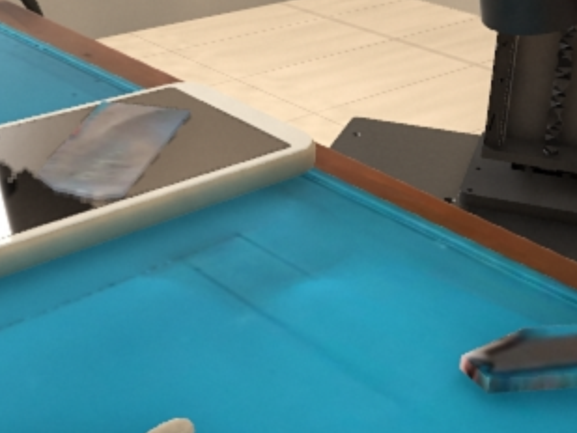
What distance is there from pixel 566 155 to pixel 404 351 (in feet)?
2.733

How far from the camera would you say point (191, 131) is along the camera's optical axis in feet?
0.899

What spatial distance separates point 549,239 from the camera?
3.049 ft

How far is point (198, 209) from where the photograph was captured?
0.821 feet

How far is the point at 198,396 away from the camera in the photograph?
0.181 m

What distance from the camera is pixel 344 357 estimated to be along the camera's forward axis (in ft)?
0.638

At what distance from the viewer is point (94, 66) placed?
35.1 cm

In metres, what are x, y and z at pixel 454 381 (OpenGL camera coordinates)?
(0.033, -0.033, -0.189)

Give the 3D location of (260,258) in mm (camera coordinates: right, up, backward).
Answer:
(-7, -10, -229)

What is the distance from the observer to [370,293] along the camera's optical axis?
8.51 inches

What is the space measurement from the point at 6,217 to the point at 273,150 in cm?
8.0

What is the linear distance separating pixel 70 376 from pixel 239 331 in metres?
0.038

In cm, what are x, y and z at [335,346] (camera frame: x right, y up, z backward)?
(1.0, -2.7, -19.8)

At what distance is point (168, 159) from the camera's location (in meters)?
0.256

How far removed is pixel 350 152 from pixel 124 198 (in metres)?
0.883

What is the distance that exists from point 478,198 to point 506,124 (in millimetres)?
96

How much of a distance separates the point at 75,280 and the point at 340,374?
6.9 centimetres

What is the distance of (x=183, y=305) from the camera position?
0.686ft
